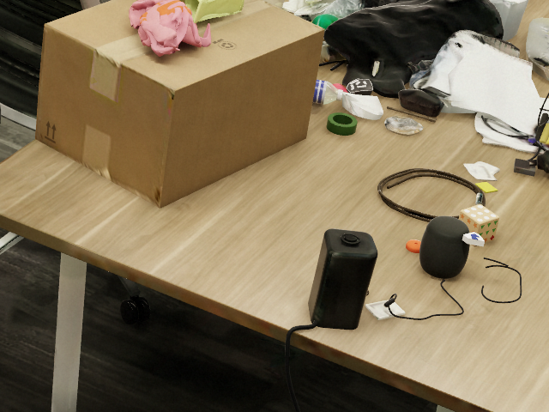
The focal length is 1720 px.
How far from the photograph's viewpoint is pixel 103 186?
3.406 meters

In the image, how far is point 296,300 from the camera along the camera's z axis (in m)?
3.152

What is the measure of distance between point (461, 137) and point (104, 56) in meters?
0.888

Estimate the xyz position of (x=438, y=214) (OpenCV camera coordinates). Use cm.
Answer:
(33.4, 1.7, 349.2)

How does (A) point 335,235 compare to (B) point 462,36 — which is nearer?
(A) point 335,235

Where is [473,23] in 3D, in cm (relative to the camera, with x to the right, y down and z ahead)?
(47.0, -43.2, 406.9)

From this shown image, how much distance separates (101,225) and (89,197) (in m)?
0.101

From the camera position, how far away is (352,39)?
4.004 m

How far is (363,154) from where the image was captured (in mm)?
3667

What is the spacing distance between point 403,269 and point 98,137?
660mm

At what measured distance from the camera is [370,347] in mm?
3057

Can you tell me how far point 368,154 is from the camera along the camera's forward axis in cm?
366.7

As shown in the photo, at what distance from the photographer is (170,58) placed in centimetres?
334.8

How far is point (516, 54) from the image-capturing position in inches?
159.20

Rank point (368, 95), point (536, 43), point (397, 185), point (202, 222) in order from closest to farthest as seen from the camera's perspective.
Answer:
point (202, 222) < point (397, 185) < point (368, 95) < point (536, 43)

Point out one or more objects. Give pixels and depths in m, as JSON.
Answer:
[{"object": "black round speaker", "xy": [448, 248], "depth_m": 3.234}, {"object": "green tape roll", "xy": [350, 121], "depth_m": 3.757}, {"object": "pink shirt", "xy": [166, 15], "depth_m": 3.345}, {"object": "tall black speaker", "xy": [348, 278], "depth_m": 3.033}, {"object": "white sheet", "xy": [486, 84], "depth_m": 3.923}]

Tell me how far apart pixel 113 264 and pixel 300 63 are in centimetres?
64.0

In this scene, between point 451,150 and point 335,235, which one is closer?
point 335,235
